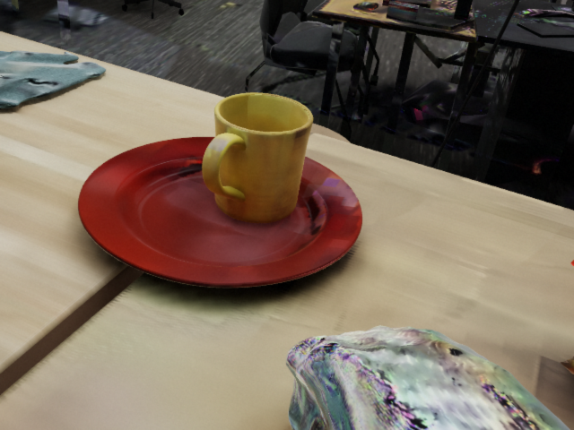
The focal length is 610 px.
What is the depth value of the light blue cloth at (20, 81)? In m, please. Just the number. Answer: 0.775
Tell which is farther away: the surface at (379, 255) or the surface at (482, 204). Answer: surface at (482, 204)
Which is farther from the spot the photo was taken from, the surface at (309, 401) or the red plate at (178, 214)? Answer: red plate at (178, 214)
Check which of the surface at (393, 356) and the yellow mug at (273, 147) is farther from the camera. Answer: yellow mug at (273, 147)
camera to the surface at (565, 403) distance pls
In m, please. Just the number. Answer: 0.438
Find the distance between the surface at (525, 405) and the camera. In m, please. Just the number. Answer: 0.288
